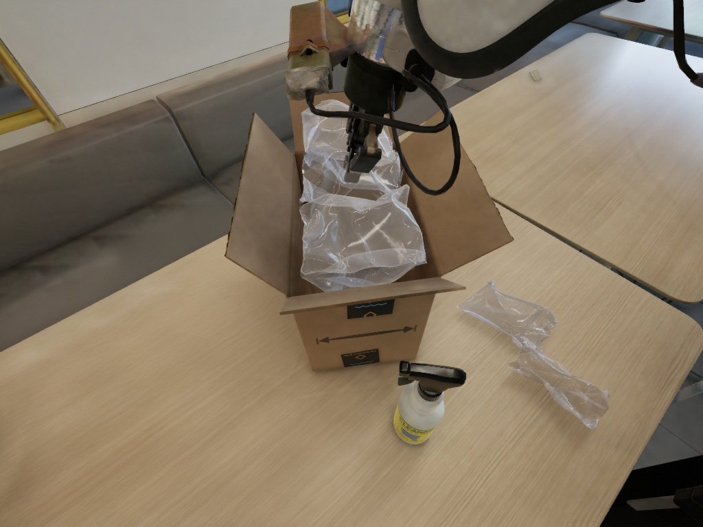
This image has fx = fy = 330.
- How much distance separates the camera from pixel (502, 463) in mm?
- ~537 mm.
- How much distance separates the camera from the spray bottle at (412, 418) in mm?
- ~465 mm.
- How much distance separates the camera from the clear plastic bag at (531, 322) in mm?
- ~631 mm.
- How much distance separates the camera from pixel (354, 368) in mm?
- ~640 mm.
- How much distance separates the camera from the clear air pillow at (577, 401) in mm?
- ~525 mm.
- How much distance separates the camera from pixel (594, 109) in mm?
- ~1240 mm.
